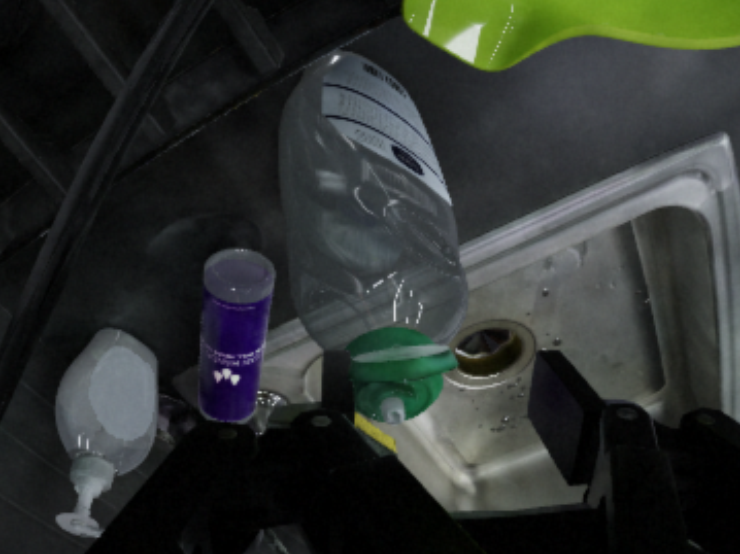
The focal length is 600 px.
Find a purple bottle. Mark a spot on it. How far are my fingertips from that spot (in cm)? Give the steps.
Where the fingertips would meet: pixel (439, 382), depth ≈ 16.8 cm
Purple bottle: pixel (223, 314), depth ≈ 38.3 cm
Forward = object depth - fingertip depth = 38.3 - 16.8 = 21.5 cm
Right of the fingertips ≈ -10.0 cm
Down from the fingertips ≈ -0.5 cm
Total distance = √(forward² + right² + down²) = √(21.5² + (-10.0)² + (-0.5)²) = 23.7 cm
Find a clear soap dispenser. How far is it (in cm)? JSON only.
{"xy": [114, 412], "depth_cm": 40.3}
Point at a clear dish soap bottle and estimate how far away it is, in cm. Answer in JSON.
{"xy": [388, 239], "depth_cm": 18.1}
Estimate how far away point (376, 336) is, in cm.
16.8
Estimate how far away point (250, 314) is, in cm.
38.5
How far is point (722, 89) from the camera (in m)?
0.331
